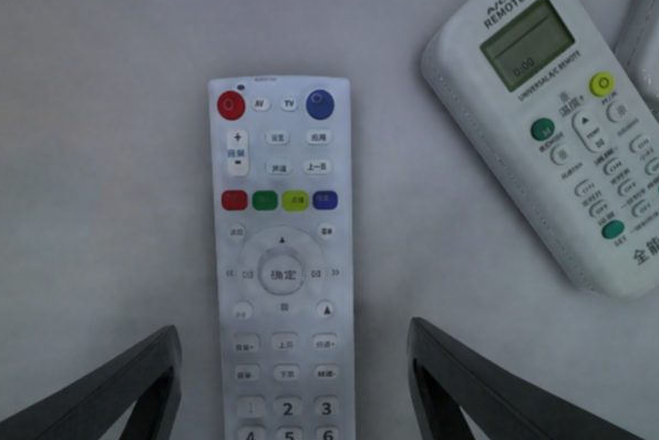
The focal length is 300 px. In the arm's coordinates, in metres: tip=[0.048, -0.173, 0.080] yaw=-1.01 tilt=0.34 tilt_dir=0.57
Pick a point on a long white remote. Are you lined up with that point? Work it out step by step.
Long white remote: pixel (270, 259)
Where the gripper would land: (293, 324)
Error right in the image ≈ -0.007 m
Error up in the image ≈ 0.025 m
Image right, in the arm's axes = (cos(yaw), sin(yaw)) = (cos(-1.01), sin(-1.01)) = (0.532, -0.847)
Image up, in the arm's axes = (-sin(yaw), cos(yaw)) = (0.847, 0.532)
Move = error right × image right + error up × image up = -0.007 × (0.532, -0.847) + 0.025 × (0.847, 0.532) = (0.017, 0.019) m
Target = tip + move = (0.048, -0.173) + (0.017, 0.019) = (0.065, -0.154) m
Length of the move = √(0.017² + 0.019²) = 0.025 m
Lined up (within 0.02 m)? 0.025 ≥ 0.02, so no
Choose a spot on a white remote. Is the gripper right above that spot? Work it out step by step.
White remote: pixel (597, 169)
Where the gripper would land: (293, 324)
Error right in the image ≈ 0.108 m
Error up in the image ≈ 0.053 m
Image right, in the arm's axes = (cos(yaw), sin(yaw)) = (cos(-1.01), sin(-1.01)) = (0.532, -0.847)
Image up, in the arm's axes = (-sin(yaw), cos(yaw)) = (0.847, 0.532)
Move = error right × image right + error up × image up = 0.108 × (0.532, -0.847) + 0.053 × (0.847, 0.532) = (0.102, -0.063) m
Target = tip + move = (0.048, -0.173) + (0.102, -0.063) = (0.150, -0.236) m
Length of the move = √(0.102² + (-0.063)²) = 0.120 m
Lined up (within 0.02 m)? 0.120 ≥ 0.02, so no
